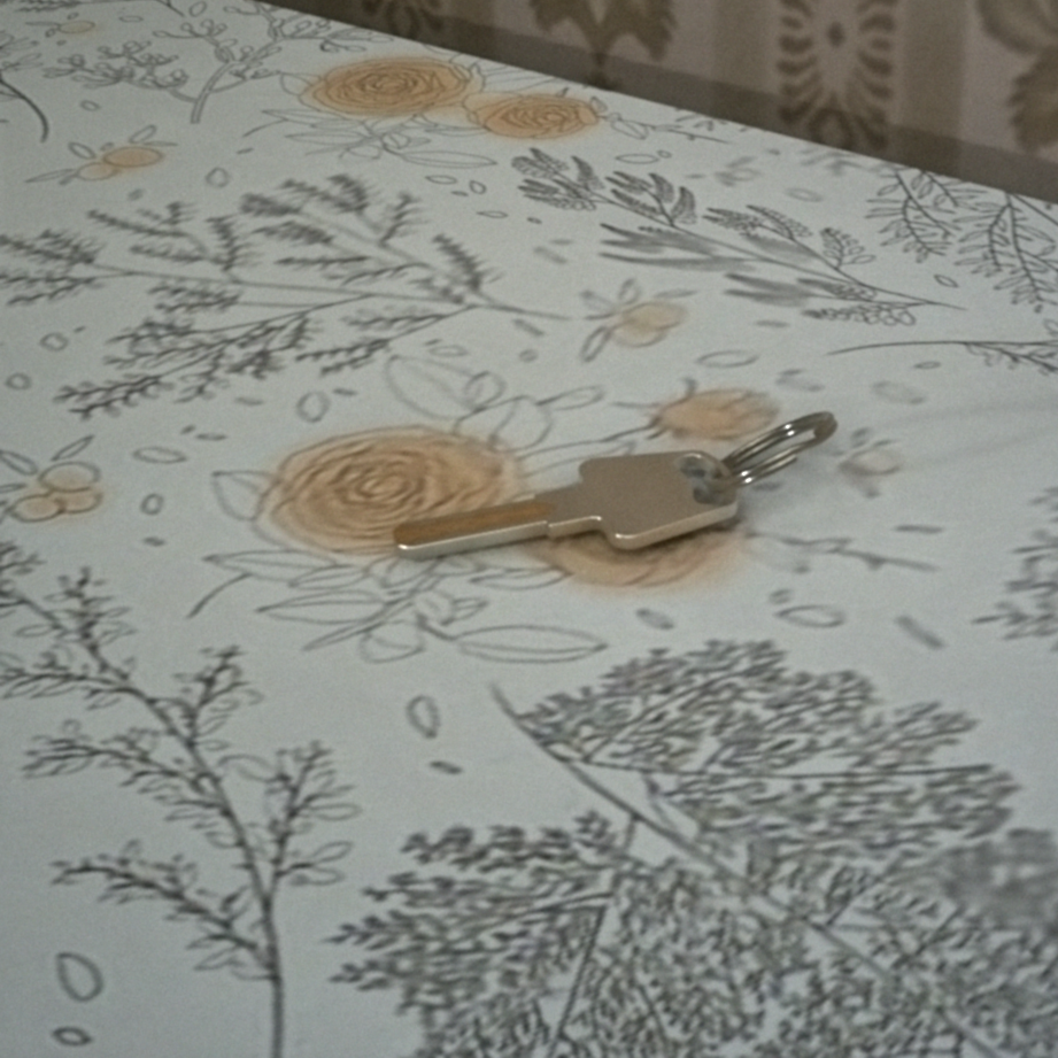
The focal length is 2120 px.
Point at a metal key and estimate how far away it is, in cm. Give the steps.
Position in the image: (639, 506)
Edge pixels: (395, 548), (784, 468)
Size in pixels = sqrt((784 - 395)^2 + (548 - 468)^2) = 397 px
True size ≈ 5.9 cm
Distance from the camera = focal length * true size / size in pixels = 2120 * 5.9 / 397 = 31.5 cm
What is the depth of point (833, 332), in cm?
37.7
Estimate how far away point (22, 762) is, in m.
0.279
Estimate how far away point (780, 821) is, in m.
0.263
